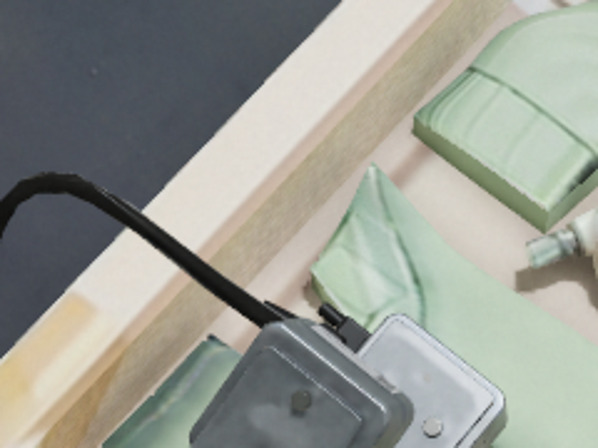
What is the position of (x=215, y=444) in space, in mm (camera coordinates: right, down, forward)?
(-21, 56, 1488)

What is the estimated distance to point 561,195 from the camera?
1805 mm

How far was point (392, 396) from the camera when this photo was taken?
148.8cm

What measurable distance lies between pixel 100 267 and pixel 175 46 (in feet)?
0.39

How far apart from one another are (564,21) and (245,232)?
0.424 ft

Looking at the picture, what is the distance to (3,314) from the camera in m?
1.81

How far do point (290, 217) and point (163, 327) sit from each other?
6.2cm

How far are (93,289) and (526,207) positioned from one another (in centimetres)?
14.6

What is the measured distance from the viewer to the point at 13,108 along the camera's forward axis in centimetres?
184.1

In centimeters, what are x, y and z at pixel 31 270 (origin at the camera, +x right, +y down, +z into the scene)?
(-8.3, 1.4, 181.9)

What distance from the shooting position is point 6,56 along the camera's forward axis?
6.064 feet

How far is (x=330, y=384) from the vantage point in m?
1.48

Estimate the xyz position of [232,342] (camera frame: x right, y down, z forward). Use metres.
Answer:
(-0.020, 0.036, 1.795)

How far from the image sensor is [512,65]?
1817 mm

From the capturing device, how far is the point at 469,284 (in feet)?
5.87

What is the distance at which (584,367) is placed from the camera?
176.8cm
